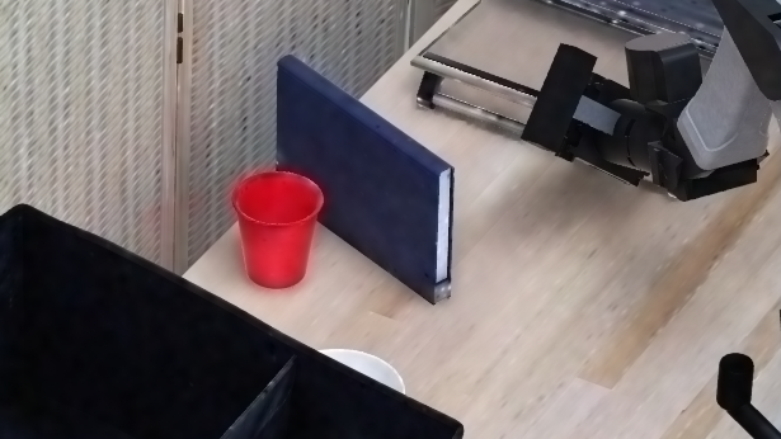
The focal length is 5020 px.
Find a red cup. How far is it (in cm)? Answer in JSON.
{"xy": [290, 216], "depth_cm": 438.8}
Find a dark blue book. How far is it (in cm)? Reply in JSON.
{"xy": [328, 126], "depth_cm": 438.1}
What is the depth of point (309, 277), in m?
4.385
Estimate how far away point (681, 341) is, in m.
4.341
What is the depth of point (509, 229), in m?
4.460
